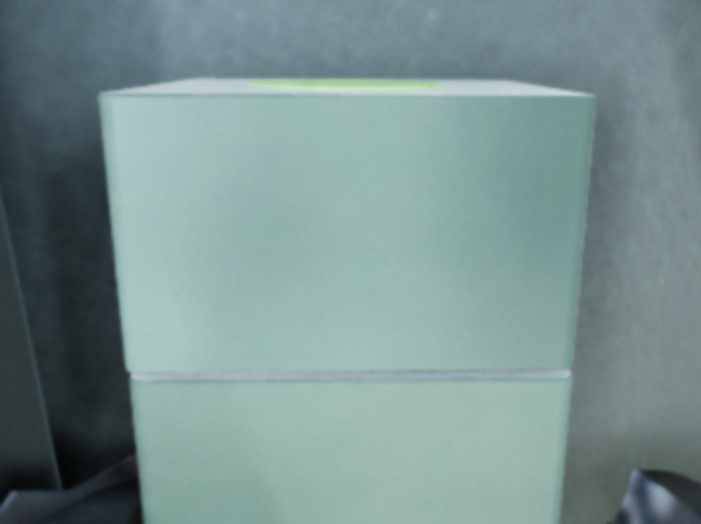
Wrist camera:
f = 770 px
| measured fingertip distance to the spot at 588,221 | 42 millimetres |
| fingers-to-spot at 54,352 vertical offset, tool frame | Up by 12 millimetres |
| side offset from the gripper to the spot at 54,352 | Left by 45 millimetres |
